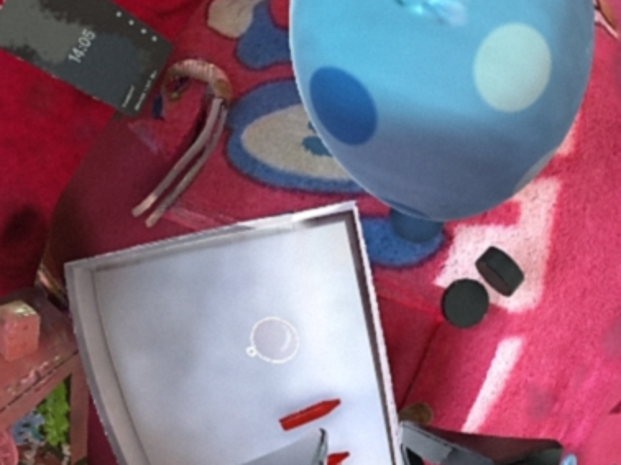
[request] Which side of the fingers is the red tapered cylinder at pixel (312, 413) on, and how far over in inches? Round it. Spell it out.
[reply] Left by one inch.
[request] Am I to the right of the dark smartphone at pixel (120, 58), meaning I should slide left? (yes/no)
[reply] Yes.
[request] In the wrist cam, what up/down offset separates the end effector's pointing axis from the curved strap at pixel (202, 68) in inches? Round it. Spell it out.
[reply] Up by nine inches.
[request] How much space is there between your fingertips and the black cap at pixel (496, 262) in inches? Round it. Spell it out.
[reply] Five inches.
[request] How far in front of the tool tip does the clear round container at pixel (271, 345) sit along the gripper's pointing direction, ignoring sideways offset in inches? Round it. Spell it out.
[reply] Three inches.
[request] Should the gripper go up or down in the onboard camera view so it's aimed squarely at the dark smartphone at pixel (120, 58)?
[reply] Up.
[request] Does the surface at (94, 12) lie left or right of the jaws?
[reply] Left.
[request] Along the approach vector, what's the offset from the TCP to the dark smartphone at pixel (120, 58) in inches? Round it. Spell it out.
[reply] Two inches.
